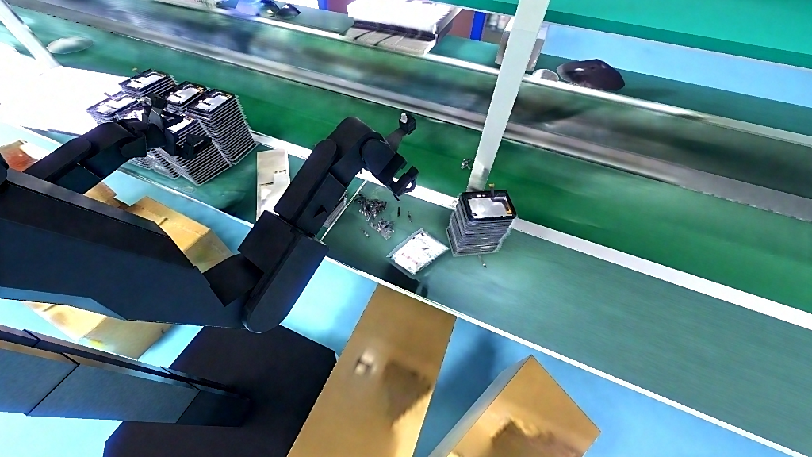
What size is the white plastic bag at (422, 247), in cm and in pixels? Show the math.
Physical span ≈ 13.4 cm
Edge pixels: (399, 265), (435, 238)
Span in the image = √((435 − 399)² + (265 − 238)²) = 45 px
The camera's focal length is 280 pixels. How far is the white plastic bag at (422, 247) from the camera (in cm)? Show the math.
Distance = focal length × physical span ÷ span in the image = 280 × 13.4 ÷ 45 = 83.4 cm
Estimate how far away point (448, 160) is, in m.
1.04
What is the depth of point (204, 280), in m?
0.34
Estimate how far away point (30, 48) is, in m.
1.23
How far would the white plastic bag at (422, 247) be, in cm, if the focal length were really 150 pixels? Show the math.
Distance = focal length × physical span ÷ span in the image = 150 × 13.4 ÷ 45 = 44.7 cm
